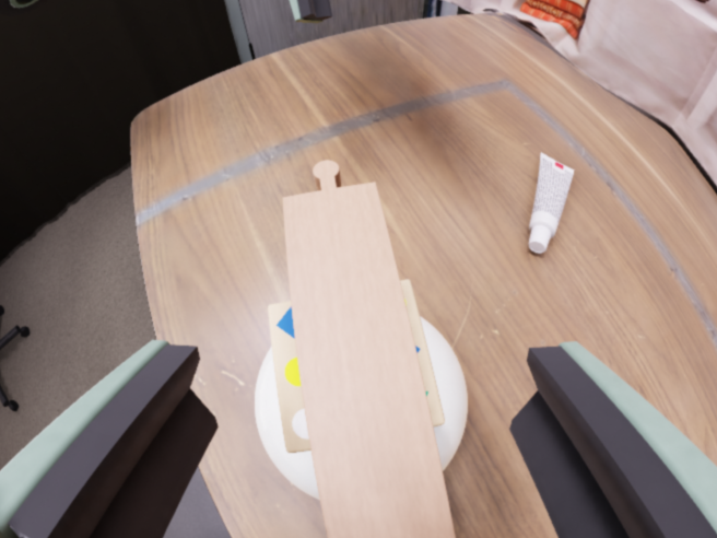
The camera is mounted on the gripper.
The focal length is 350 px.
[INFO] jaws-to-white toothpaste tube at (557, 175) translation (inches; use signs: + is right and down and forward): +7.1, -2.0, +9.7
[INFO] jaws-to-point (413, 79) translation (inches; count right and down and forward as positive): +2.1, -6.4, +14.5
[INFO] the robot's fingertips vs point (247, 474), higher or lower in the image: higher
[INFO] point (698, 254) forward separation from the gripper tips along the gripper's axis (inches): 8.3
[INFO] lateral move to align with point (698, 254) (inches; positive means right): +14.8
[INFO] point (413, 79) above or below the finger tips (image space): above
